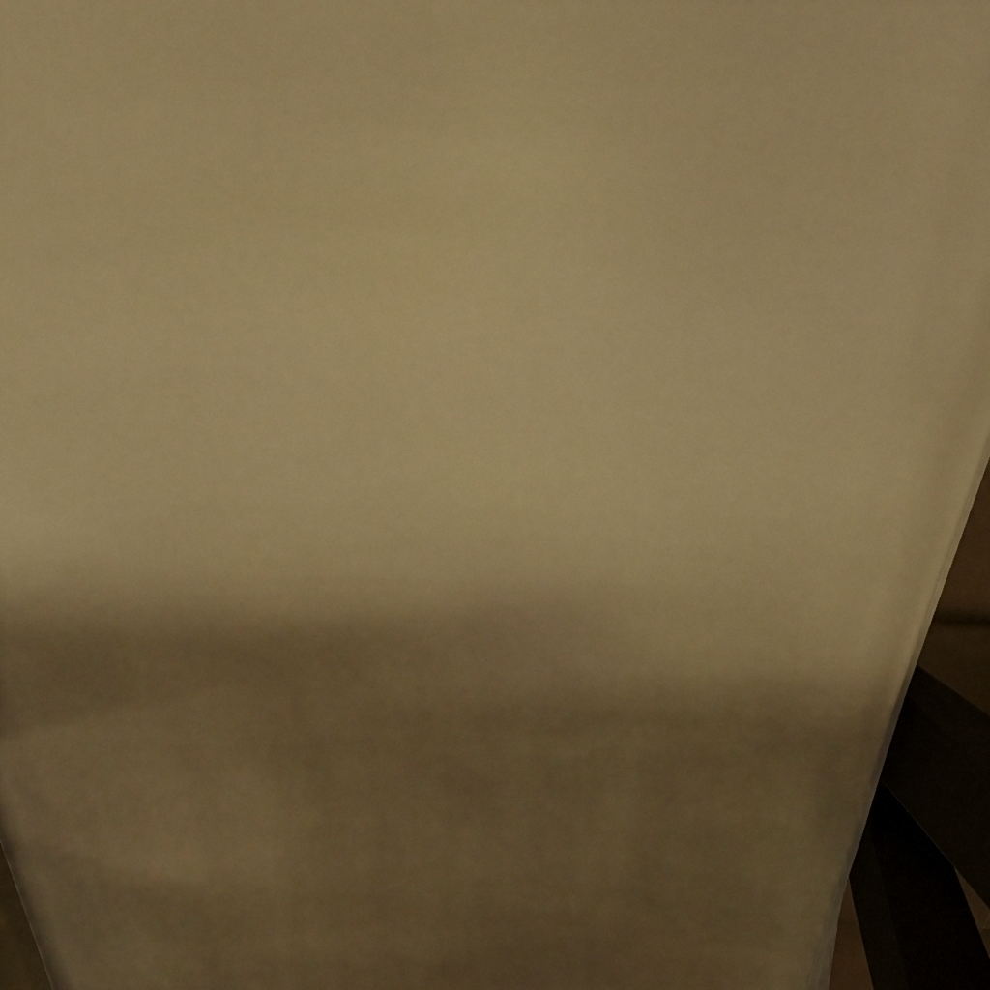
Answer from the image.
(1) What advance is still needed to bring the fingertips level with the point at column 10, row 905?
Solution: 1.3 centimetres
(2) Work out how far left or right the point at column 10, row 905 is from the claw.
Solution: 5.8 centimetres left
